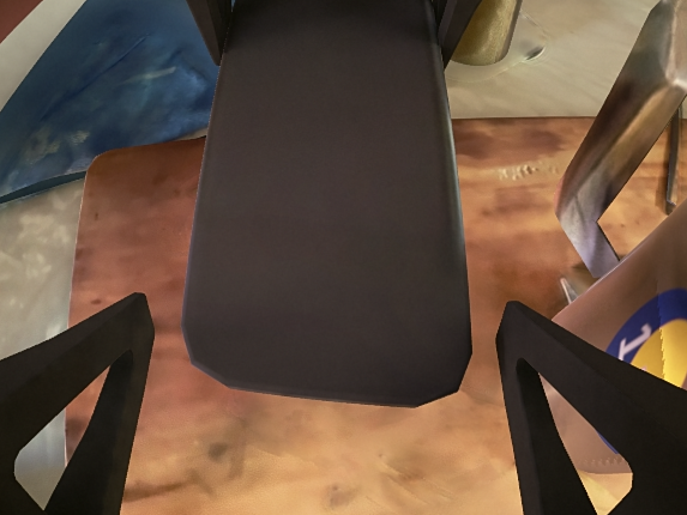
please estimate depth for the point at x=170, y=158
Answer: Looks like 27.3 cm.
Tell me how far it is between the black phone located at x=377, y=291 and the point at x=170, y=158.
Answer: About 20.3 cm, straight-line.
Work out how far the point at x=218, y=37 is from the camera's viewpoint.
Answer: Its depth is about 14.7 cm.
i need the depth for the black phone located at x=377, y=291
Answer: The depth is 12.1 cm.
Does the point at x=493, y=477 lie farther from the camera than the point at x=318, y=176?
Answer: yep
